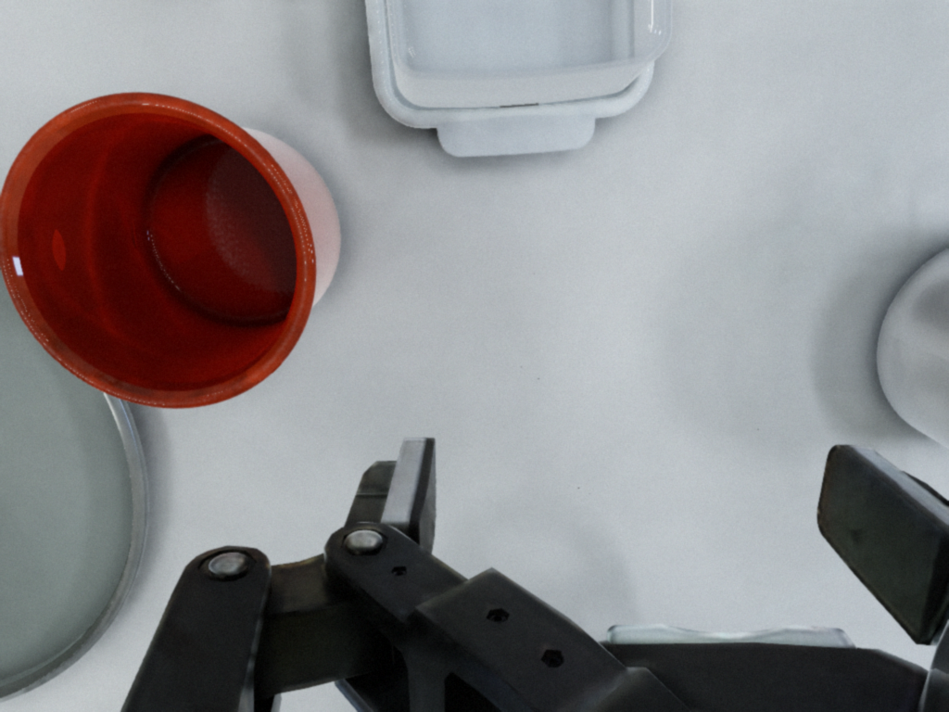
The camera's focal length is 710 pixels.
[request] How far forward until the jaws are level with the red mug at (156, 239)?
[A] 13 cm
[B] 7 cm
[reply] A
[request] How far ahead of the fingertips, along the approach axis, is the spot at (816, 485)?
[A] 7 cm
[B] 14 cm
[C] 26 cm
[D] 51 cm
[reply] B
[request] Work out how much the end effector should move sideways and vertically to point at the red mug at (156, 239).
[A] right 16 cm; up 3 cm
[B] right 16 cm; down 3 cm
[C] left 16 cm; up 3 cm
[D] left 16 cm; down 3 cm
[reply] C
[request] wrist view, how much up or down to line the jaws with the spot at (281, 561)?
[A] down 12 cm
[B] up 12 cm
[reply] A
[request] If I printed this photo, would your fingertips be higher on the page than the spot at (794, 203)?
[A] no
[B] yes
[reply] A
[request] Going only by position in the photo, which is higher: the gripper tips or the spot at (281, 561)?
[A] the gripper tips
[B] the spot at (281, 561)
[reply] A
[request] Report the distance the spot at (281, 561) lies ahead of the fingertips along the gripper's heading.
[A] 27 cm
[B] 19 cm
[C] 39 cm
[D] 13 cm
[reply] D
